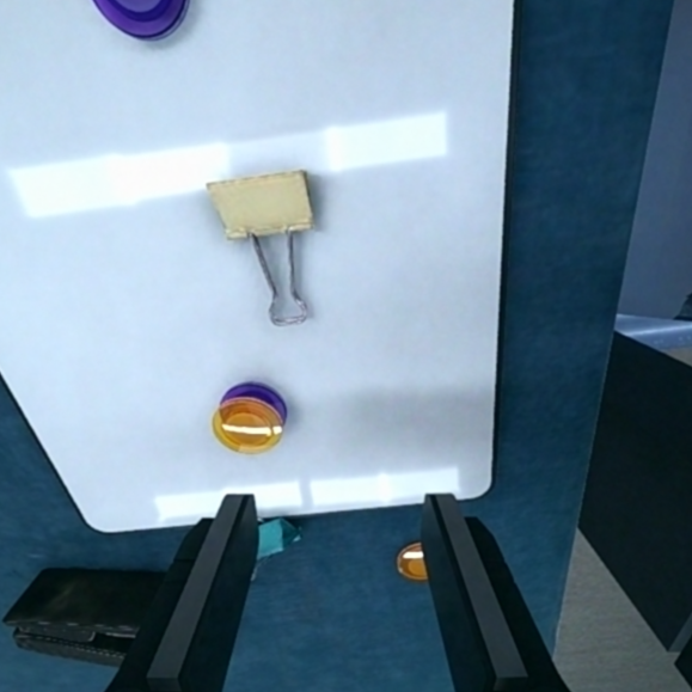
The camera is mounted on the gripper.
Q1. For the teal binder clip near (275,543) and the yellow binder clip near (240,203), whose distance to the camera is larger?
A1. the teal binder clip

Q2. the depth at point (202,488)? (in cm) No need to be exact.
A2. 17 centimeters

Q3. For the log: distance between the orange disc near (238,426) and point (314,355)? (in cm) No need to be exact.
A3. 4 centimeters

